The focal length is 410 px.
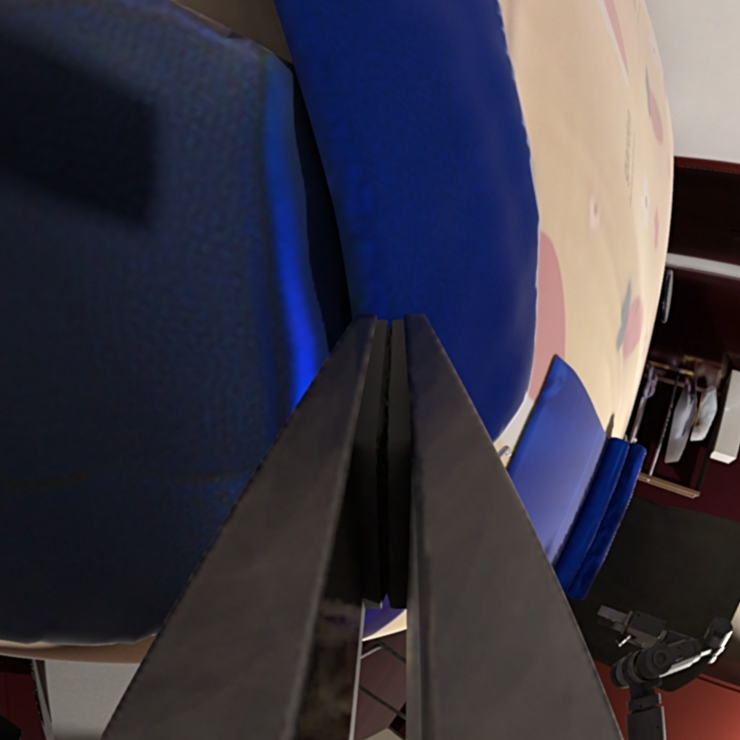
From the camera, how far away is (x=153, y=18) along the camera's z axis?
0.209 ft

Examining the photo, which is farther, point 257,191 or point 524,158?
point 524,158

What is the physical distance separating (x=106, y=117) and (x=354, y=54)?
0.074 m

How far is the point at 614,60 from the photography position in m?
0.385

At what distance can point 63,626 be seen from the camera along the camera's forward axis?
89mm

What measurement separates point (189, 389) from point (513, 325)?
0.442ft

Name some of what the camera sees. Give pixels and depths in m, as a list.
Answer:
- rolled blue towel (592, 503): 0.640 m

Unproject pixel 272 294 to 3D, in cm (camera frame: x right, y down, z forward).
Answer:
(-2.8, -2.1, 11.3)

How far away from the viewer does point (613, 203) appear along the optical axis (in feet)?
1.312

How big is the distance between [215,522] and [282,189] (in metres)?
0.106

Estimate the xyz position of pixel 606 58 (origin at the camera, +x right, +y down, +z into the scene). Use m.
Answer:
(0.303, -0.400, 0.349)

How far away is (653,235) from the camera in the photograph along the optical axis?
74.0 cm

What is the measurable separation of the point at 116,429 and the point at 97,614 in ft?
0.229

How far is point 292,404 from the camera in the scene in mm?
127

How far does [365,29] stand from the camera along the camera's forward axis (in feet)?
0.323

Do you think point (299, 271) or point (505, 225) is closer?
point (299, 271)

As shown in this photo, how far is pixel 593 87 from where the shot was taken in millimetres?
310
